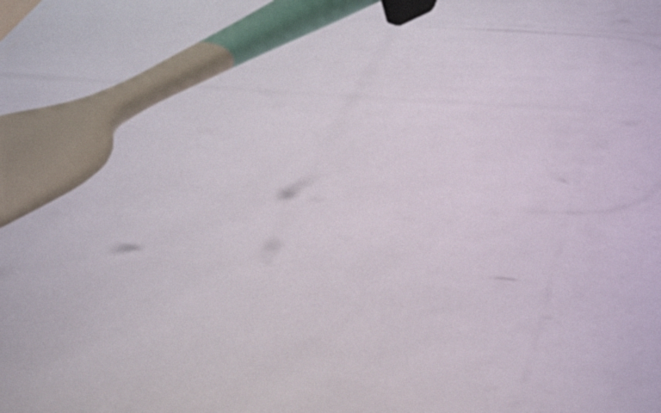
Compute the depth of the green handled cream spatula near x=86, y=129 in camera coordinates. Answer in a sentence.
In camera coordinates, the green handled cream spatula near x=86, y=129 has a depth of 399 mm.
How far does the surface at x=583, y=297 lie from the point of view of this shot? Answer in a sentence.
The camera's distance to the surface at x=583, y=297 comes out to 533 mm.
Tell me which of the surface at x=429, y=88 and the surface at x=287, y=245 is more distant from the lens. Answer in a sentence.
Out of the surface at x=429, y=88 and the surface at x=287, y=245, the one further from the camera is the surface at x=429, y=88.
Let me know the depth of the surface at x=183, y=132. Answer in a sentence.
The camera sees the surface at x=183, y=132 at a depth of 637 mm.
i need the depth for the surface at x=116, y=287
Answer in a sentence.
The camera sees the surface at x=116, y=287 at a depth of 543 mm.
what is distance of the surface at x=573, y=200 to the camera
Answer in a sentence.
The depth of the surface at x=573, y=200 is 586 mm.
